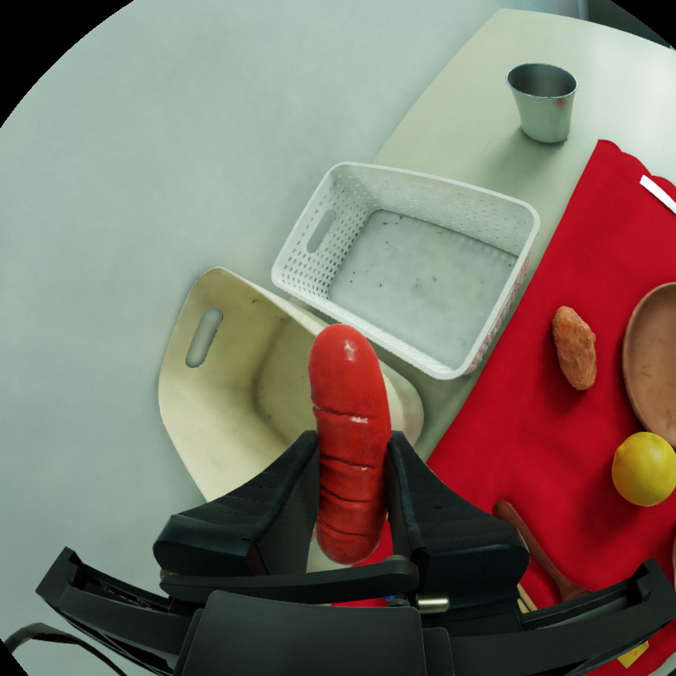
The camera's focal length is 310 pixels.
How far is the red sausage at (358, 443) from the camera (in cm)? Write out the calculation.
True size: about 2.3 cm
Endpoints: (319, 445), (387, 442)
Apparent size = sqrt((387 - 319)^2 + (445 - 442)^2) = 68 px
Distance from the camera = focal length * true size / apparent size = 310 * 2.3 / 68 = 10.5 cm
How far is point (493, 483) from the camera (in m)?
0.256
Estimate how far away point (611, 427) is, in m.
0.212
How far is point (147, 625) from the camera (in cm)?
2.9
